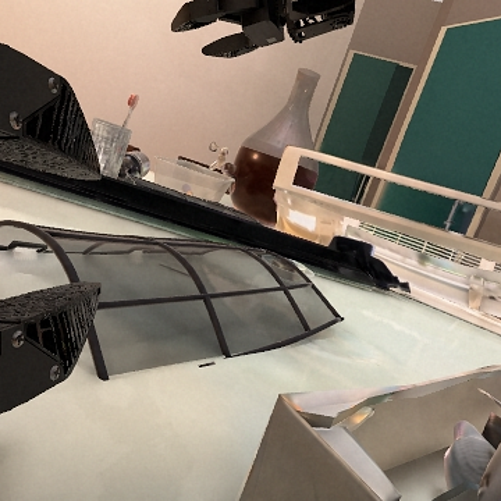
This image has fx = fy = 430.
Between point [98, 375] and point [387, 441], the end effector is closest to point [98, 375].
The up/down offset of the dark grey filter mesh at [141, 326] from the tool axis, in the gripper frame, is 65 mm down.
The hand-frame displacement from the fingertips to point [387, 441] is 141 mm right, 113 mm down and 44 mm forward.
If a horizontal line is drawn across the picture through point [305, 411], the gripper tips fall above it.
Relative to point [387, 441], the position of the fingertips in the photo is higher.
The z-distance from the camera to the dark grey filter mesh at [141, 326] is 295 mm.
